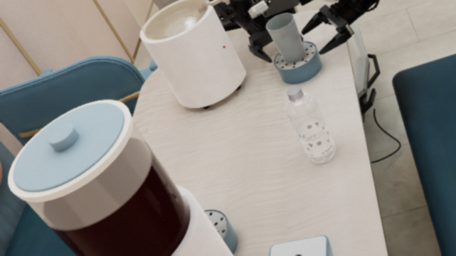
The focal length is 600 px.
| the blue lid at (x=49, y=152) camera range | 3 feet. |
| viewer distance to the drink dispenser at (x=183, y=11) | 5 feet. |
